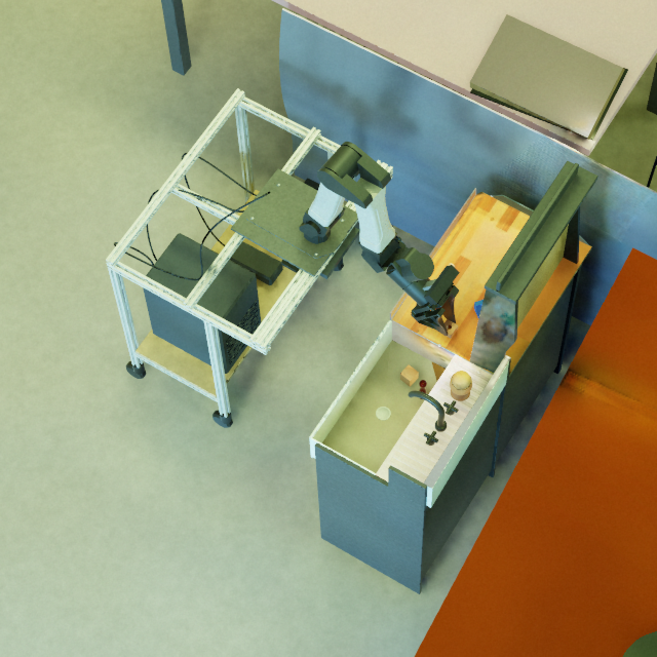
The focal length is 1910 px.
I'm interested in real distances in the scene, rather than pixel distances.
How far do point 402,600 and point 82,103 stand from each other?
5.441 ft

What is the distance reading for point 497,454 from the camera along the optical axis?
4551 millimetres

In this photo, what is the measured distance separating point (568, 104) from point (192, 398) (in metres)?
1.209

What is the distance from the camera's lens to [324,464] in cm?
417.7

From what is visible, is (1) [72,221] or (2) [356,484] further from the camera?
(1) [72,221]

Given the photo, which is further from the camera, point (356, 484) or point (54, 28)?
point (54, 28)

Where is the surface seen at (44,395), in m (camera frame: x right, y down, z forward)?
(-0.711, 0.168, 4.793)

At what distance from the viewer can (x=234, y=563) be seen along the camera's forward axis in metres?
4.574

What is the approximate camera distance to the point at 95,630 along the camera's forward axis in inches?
177.29

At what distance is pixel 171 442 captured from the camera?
4725 millimetres

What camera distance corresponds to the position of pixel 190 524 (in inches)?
182.02

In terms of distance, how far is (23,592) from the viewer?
4551 millimetres

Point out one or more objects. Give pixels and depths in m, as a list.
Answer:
- flat grey slab [547, 92]: 4.319 m

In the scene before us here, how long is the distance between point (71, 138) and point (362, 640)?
1.610 meters

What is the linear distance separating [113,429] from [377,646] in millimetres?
858

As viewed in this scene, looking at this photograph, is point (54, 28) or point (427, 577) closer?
point (427, 577)

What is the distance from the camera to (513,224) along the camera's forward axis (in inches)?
171.97

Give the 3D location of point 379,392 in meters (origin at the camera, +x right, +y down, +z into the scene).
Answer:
(0.114, 0.144, 4.280)
